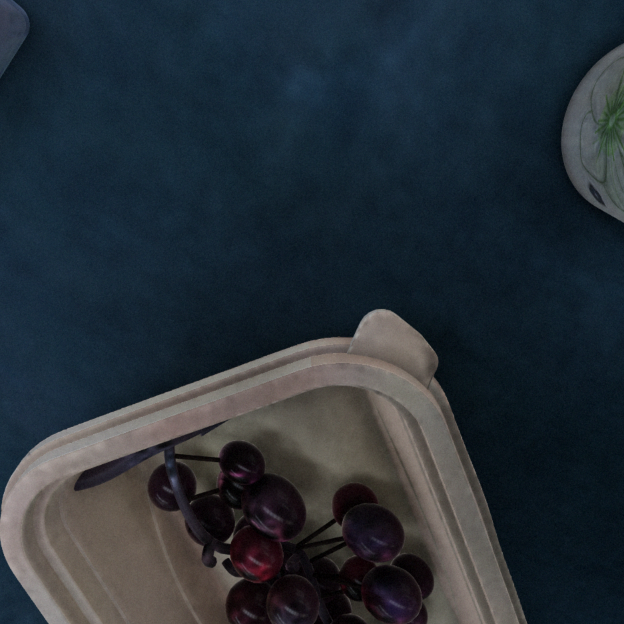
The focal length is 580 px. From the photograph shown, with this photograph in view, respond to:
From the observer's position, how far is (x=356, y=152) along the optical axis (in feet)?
0.58

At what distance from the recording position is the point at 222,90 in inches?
6.69

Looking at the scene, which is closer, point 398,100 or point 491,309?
point 398,100

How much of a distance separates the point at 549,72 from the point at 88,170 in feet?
0.46

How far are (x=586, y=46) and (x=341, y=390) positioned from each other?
12.8 centimetres

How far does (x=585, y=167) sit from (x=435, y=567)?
15.3 cm

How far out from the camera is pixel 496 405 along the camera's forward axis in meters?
0.20

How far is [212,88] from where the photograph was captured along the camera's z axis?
0.17m

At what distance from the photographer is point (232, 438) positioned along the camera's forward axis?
204mm

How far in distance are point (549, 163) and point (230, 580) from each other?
0.19 metres

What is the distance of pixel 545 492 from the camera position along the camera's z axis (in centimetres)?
21.3

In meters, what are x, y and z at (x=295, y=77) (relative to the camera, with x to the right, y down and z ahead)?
(-0.005, -0.068, 0.169)

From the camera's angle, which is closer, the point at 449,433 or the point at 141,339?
the point at 449,433

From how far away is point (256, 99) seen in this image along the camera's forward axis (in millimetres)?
171

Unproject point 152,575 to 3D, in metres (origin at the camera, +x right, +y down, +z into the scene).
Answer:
(-0.053, 0.088, 0.191)

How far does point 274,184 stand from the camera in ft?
0.58

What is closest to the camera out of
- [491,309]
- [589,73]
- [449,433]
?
[449,433]

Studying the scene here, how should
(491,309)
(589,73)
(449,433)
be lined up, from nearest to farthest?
(449,433), (589,73), (491,309)

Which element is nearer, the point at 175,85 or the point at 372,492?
the point at 175,85

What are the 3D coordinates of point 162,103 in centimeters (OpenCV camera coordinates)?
(-4.4, -6.2, 17.1)

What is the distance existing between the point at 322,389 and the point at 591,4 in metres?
0.14

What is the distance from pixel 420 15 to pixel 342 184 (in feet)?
0.17

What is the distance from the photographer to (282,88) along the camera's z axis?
0.557 ft
